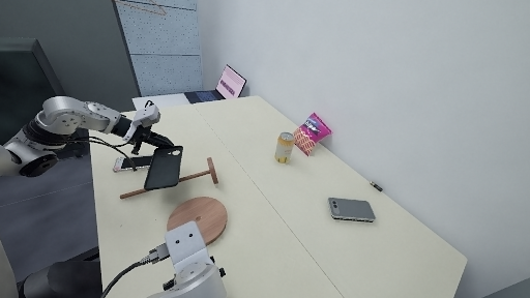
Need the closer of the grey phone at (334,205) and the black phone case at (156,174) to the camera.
The black phone case.
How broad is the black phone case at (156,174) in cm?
Around 8.0 cm across.
